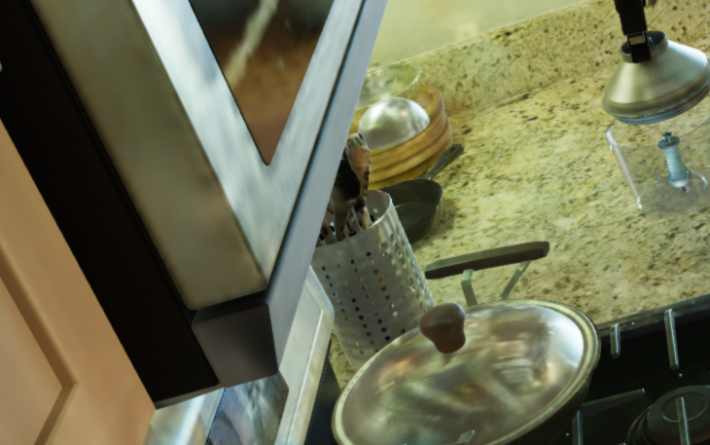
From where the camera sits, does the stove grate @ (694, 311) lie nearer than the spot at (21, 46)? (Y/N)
N.
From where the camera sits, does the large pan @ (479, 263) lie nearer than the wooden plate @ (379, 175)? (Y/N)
Y.
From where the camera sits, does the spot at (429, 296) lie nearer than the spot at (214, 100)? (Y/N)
N.
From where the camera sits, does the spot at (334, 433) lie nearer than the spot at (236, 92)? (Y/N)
N.
